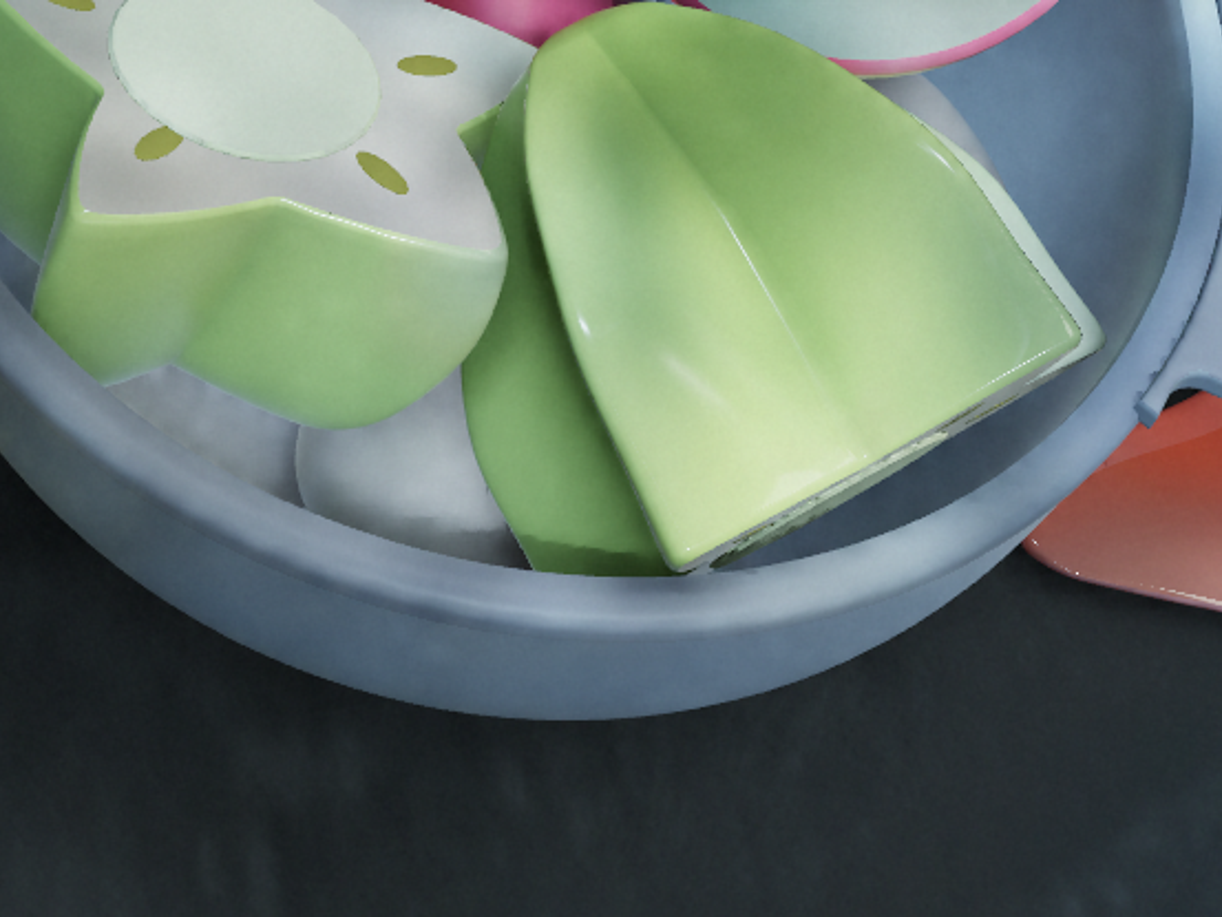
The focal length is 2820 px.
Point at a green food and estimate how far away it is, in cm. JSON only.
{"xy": [650, 398], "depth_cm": 21.2}
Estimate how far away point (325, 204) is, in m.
0.223
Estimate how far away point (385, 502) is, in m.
0.245
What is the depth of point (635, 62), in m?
0.229
